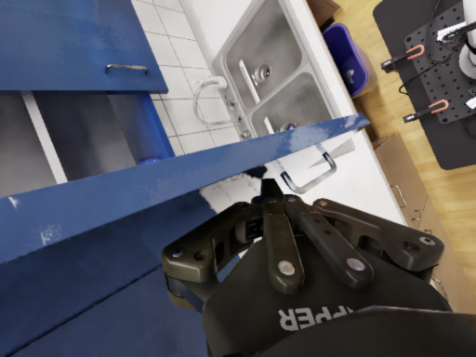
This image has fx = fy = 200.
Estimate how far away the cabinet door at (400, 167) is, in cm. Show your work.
Real span: about 39.9 cm
Opposite edges: (387, 140), (422, 212)
Span in the image = sqrt((422 - 387)^2 + (212 - 140)^2) = 80 px
Depth = focal length * real span / span in the image = 200 * 39.9 / 80 = 99.8 cm
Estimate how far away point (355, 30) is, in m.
1.37
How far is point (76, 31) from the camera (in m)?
0.50
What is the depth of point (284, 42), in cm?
101.0
